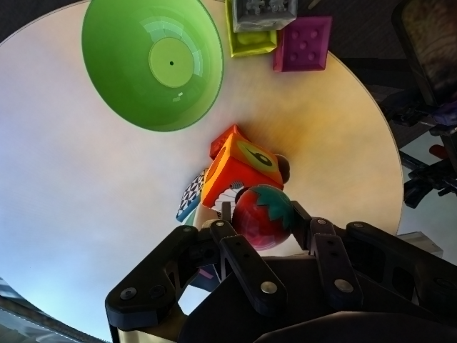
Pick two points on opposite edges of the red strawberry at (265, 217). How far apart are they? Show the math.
True size ≈ 4.3 cm
Edge pixels: (241, 196), (288, 237)
Apparent size = √((288 − 241)² + (237 − 196)²) = 62 px
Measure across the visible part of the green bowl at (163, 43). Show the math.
True size ≈ 15.4 cm
Edge pixels: (85, 66), (224, 66)
Apparent size = 224 − 85 = 139 px
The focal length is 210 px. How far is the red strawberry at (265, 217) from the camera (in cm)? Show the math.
Distance = focal length × true size / apparent size = 210 × 4.3 / 62 = 14.6 cm
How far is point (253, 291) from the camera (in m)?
0.071
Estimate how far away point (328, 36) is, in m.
0.246
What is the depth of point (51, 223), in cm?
43.7
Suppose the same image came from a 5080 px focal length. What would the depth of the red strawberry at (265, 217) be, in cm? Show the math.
Distance = focal length × true size / apparent size = 5080 × 4.3 / 62 = 352.3 cm
